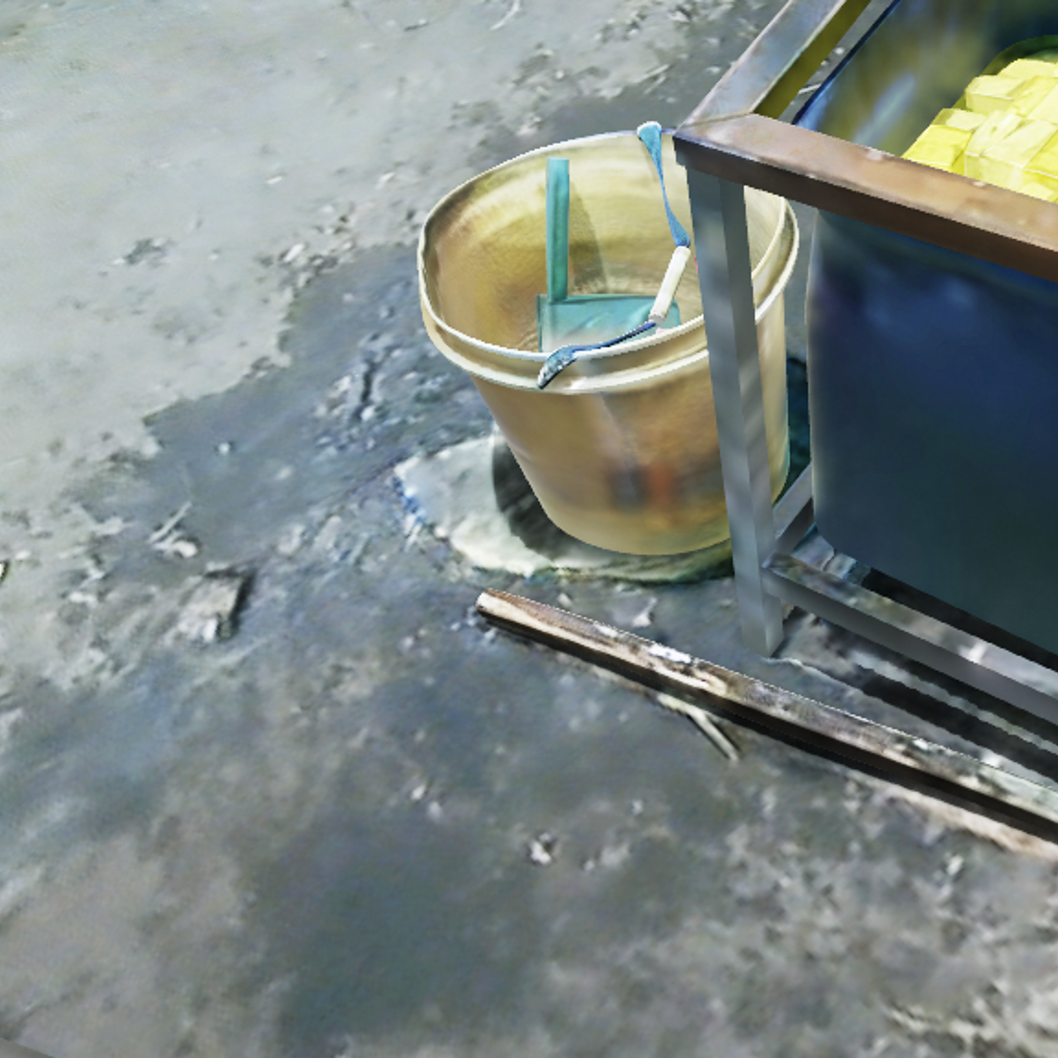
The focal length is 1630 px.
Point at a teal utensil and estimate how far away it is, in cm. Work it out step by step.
Position in the image: (553, 223)
Opposite edges: (557, 156), (557, 260)
Span in pixels = 260 - 156 = 104 px
Real span ≈ 7.9 cm
Distance = focal length × real span / span in pixels = 1630 × 7.9 / 104 = 123.8 cm
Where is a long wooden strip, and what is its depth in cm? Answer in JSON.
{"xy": [739, 695], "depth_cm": 117.7}
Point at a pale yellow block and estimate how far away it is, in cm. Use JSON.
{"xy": [1031, 138], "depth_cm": 98.3}
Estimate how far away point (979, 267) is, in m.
0.853
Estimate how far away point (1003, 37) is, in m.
1.066
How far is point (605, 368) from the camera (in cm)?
112.2
